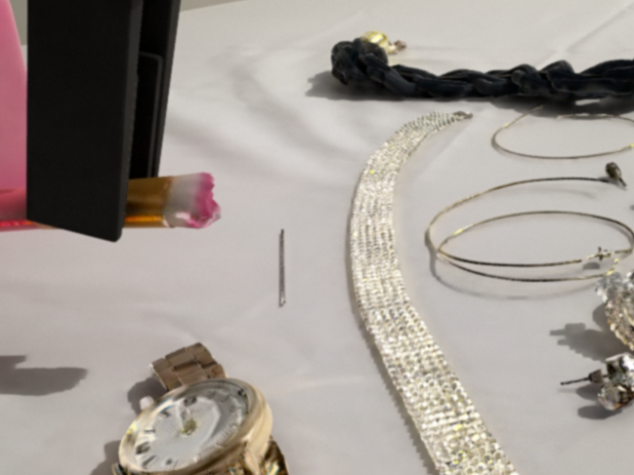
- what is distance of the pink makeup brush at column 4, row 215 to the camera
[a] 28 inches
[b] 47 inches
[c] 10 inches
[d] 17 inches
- c
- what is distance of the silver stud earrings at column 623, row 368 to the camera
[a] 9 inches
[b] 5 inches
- a
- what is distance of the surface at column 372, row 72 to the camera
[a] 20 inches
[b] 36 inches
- a
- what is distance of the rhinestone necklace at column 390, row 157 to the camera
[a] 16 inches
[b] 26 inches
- a
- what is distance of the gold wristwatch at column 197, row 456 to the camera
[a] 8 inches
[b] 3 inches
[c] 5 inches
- a
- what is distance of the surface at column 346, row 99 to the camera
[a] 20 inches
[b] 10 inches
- a
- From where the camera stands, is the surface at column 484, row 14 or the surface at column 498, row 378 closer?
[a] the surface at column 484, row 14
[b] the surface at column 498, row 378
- b
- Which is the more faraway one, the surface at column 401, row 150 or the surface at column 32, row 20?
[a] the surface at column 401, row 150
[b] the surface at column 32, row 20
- a
